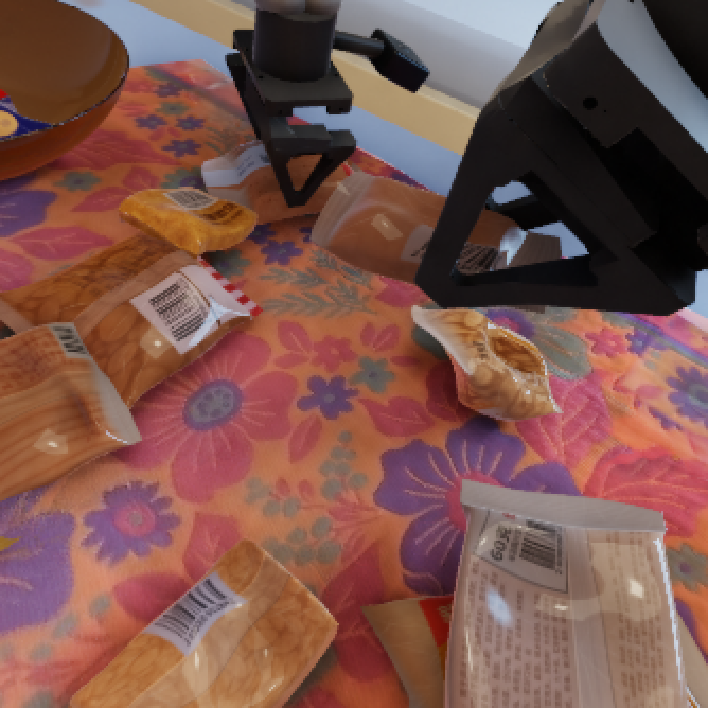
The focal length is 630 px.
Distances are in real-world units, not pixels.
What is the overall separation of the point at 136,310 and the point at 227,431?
0.09 meters

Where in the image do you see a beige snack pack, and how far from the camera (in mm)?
[583,664], 276 mm

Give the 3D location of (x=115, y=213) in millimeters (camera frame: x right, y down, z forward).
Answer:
(-184, -112, 489)

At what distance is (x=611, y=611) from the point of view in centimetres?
29.0

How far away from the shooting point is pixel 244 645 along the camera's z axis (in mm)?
281

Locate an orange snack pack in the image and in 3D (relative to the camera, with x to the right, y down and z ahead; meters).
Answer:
(236, 683), at (-0.045, 0.127, 0.272)

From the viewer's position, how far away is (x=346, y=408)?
400 millimetres

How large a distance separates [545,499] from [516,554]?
44mm

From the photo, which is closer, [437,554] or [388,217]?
[388,217]

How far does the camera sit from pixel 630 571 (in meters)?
0.30

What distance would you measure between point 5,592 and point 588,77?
12.24 inches

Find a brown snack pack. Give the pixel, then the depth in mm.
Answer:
[5,403], 345 mm

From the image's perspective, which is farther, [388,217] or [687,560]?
[687,560]

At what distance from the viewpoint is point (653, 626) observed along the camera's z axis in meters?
0.28

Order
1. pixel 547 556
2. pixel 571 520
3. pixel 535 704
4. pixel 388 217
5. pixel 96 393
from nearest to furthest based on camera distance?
pixel 388 217 → pixel 535 704 → pixel 547 556 → pixel 571 520 → pixel 96 393

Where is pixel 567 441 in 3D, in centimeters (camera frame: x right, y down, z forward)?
(13.7, 5.4, 40.4)

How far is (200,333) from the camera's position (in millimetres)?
389

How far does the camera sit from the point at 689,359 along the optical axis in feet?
1.54

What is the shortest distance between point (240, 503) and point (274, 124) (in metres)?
0.25

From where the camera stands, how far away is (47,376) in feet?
1.16

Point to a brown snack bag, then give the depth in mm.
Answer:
[117, 299], 382 mm
